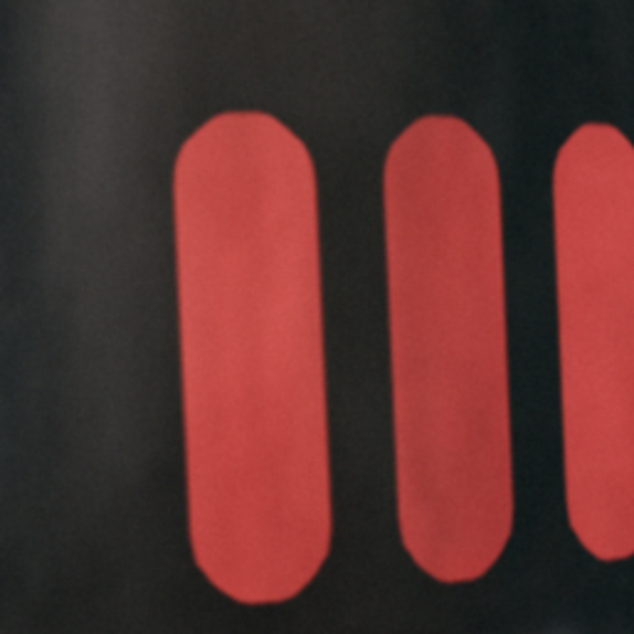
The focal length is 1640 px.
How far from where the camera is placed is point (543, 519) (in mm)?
63

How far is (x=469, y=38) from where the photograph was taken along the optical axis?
0.06m

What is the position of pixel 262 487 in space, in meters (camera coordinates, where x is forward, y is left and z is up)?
(0.057, 0.002, -0.006)

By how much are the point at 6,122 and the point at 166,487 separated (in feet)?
0.04

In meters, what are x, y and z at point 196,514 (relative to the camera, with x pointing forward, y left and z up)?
(0.057, 0.004, -0.007)

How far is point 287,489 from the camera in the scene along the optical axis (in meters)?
0.06

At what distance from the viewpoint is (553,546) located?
2.49 inches

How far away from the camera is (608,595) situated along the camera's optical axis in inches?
2.55

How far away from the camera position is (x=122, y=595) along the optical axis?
56 mm

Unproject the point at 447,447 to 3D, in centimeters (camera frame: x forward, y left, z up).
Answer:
(6.1, -0.5, -0.5)

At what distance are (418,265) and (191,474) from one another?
0.01 m

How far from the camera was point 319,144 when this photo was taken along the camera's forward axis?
0.06m

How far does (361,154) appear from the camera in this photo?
5.9cm

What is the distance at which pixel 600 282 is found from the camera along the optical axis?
0.214ft
